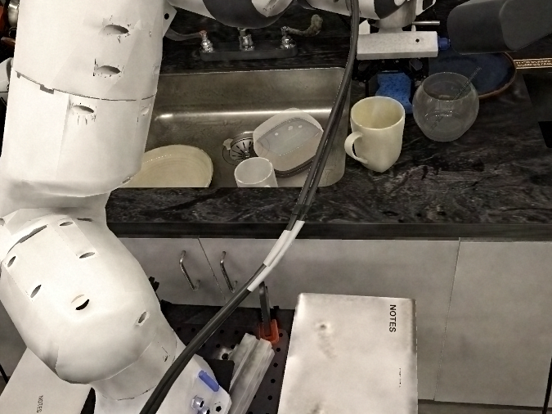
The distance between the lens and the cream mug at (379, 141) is 0.838m.
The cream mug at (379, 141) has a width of 0.089m.
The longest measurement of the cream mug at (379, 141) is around 0.131m.
